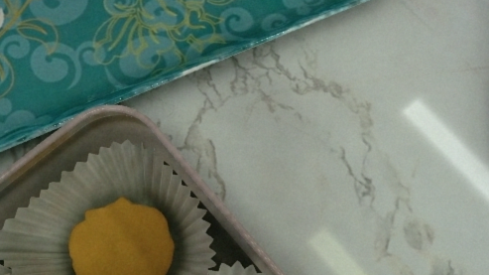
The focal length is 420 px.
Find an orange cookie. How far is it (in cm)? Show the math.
Position in the image: (130, 266)
Edges: (73, 268), (168, 231)
Span in the image = sqrt((168 - 73)^2 + (268 - 231)^2) = 102 px
True span: about 4.1 cm
Distance = focal length * true span / span in the image = 420 * 4.1 / 102 = 16.9 cm
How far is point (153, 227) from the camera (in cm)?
17.1
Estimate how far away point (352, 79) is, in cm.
20.4
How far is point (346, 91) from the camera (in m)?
0.20
